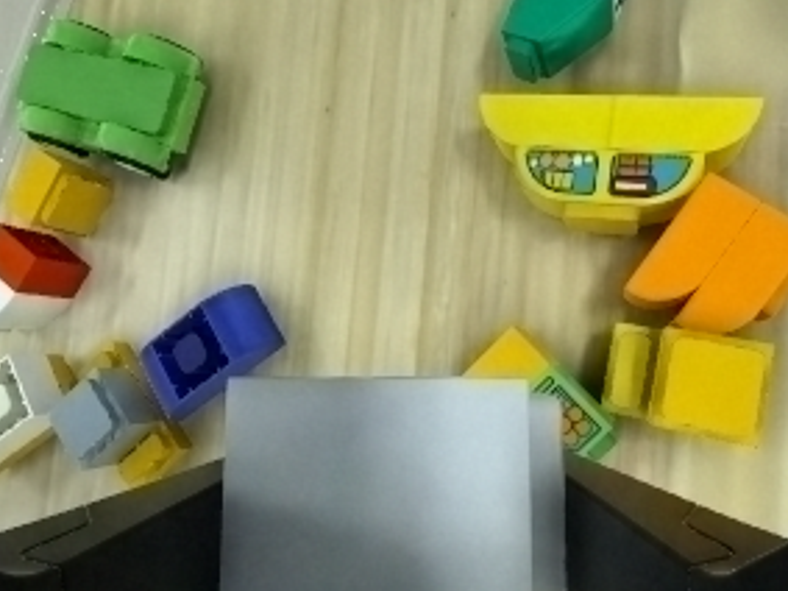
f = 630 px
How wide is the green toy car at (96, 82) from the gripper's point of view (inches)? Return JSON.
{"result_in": 2.2}

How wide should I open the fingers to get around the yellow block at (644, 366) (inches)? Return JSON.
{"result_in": 1.2}

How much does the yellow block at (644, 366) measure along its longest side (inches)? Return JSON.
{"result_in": 2.0}

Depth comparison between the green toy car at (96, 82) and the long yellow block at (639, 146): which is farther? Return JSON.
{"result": "green toy car"}

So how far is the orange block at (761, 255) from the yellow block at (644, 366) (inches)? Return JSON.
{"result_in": 2.0}

